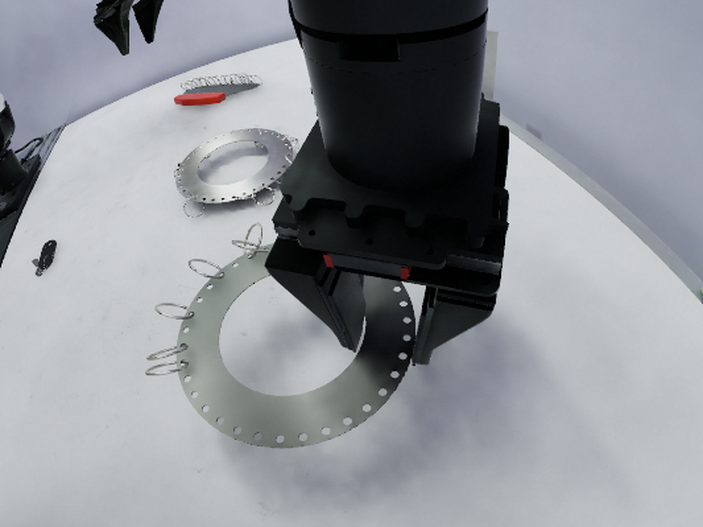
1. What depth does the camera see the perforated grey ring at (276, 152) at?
about 43.9 centimeters
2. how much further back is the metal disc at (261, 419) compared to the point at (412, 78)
about 8.7 centimeters
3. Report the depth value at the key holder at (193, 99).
about 62.3 centimeters
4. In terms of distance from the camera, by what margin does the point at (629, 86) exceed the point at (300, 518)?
about 10.2 centimeters
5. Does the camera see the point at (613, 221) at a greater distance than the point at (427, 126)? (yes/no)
yes
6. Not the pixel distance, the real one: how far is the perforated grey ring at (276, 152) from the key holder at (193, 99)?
about 31.0 centimeters
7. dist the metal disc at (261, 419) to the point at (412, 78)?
about 16.3 centimeters
